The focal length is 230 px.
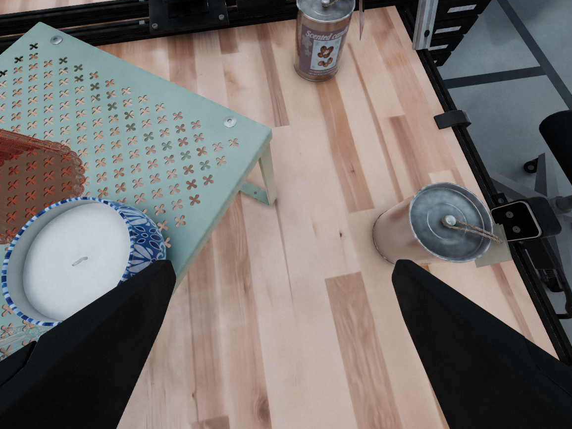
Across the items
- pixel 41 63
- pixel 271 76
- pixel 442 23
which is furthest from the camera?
pixel 442 23

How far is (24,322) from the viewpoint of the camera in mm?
267

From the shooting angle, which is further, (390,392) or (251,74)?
(251,74)

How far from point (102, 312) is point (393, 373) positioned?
0.984 feet

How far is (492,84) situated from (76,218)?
78.76 inches

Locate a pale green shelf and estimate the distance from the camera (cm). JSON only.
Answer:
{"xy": [193, 109], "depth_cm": 16.6}

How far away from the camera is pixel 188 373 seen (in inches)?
10.07

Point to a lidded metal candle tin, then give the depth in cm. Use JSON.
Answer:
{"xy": [318, 62], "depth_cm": 32.7}

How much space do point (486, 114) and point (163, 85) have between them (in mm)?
1756

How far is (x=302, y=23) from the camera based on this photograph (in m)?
0.287

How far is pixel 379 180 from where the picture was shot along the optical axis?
31.8cm

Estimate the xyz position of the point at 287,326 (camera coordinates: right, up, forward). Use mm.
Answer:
(2, -129, 269)

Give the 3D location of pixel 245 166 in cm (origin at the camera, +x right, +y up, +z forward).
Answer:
(-2.8, 3.3, 15.5)

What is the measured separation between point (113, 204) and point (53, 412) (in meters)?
0.091

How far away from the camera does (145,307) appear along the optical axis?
6.8 cm

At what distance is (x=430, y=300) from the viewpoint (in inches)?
2.51

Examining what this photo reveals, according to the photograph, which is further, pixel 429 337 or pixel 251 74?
pixel 251 74

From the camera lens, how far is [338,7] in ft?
0.942

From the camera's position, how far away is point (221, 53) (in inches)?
14.77
